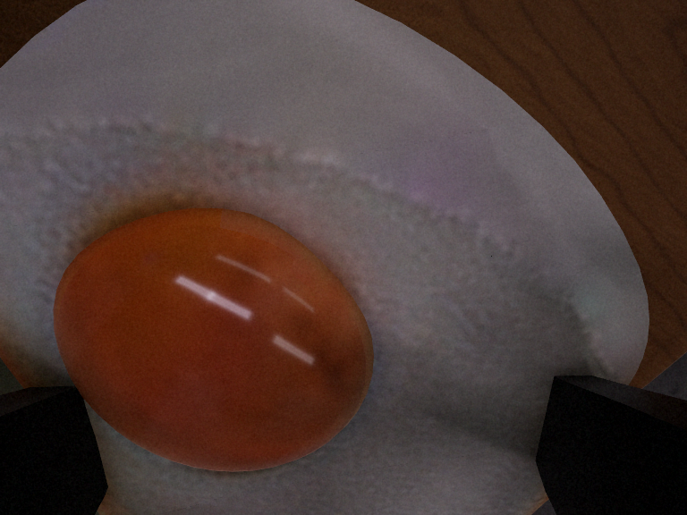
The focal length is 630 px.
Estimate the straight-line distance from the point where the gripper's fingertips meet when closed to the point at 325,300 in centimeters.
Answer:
3.0

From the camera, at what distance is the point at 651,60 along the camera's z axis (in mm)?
130

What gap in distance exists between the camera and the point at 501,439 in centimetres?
9.0

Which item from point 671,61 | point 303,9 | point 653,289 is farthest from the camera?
point 653,289

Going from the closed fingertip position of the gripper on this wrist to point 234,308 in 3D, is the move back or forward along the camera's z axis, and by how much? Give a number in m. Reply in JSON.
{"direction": "back", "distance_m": 0.030}

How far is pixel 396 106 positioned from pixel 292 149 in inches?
0.48

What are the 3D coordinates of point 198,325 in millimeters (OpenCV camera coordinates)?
(-16, 7, 70)

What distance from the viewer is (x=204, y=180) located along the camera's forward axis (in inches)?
2.72

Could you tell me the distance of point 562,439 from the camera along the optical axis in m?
0.083

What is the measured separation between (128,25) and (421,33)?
0.079 metres

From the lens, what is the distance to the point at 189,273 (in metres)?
0.069

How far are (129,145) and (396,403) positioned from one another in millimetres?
48

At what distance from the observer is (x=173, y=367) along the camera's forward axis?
71 millimetres

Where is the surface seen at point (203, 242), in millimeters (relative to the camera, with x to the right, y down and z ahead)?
(-15, -2, 69)

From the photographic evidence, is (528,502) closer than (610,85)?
Yes

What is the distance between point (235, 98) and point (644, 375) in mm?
152

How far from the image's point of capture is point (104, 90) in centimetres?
6.3

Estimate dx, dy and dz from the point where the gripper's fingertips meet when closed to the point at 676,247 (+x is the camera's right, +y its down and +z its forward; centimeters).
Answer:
(8.4, -2.2, 5.3)

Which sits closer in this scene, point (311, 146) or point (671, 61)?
point (311, 146)

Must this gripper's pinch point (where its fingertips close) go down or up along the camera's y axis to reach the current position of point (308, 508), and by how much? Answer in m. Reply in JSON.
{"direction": "down", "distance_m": 0.020}

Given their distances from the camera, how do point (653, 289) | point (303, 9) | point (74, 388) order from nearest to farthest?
point (303, 9) → point (74, 388) → point (653, 289)

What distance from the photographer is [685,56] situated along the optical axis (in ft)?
0.426

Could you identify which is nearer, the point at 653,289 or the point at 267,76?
the point at 267,76

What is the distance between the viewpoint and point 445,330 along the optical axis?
0.265 ft

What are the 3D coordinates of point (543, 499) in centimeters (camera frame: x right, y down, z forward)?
(3.1, 3.8, 9.8)

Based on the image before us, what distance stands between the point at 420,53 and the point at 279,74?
0.014 metres
